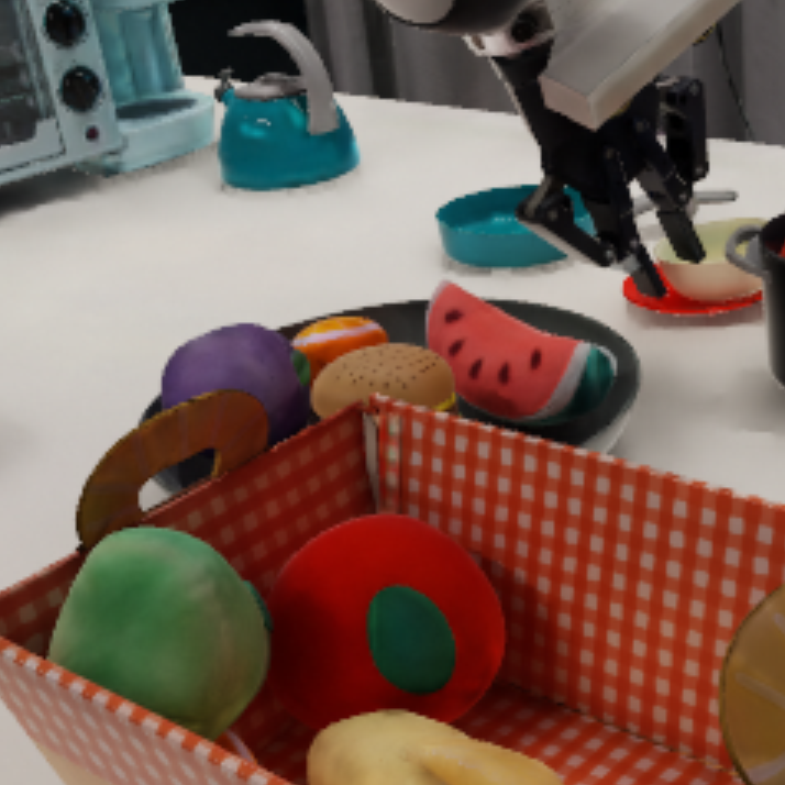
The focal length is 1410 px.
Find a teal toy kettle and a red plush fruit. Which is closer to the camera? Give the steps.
Teal toy kettle: at (249, 130), depth ≈ 117.5 cm
Red plush fruit: at (347, 595), depth ≈ 45.0 cm
Depths: 45.0 < 117.5
Closer to the camera: red plush fruit
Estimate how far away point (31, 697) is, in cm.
41.0
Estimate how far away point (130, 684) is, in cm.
40.1
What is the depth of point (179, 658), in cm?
40.1
